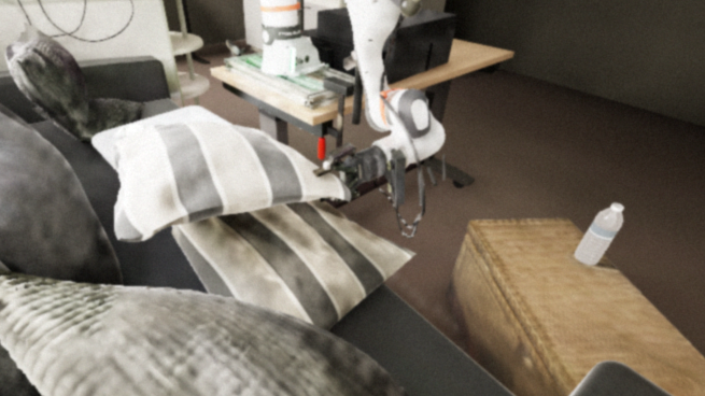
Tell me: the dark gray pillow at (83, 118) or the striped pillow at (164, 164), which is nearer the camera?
The striped pillow.
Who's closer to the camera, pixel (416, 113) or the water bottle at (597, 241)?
Pixel (416, 113).
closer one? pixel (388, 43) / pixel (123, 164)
Pixel (123, 164).
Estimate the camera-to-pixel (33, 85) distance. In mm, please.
1069 millimetres.
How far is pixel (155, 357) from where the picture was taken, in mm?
299 millimetres.
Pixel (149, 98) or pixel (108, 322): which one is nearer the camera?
Pixel (108, 322).
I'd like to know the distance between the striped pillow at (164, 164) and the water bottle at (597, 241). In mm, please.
1144 millimetres.
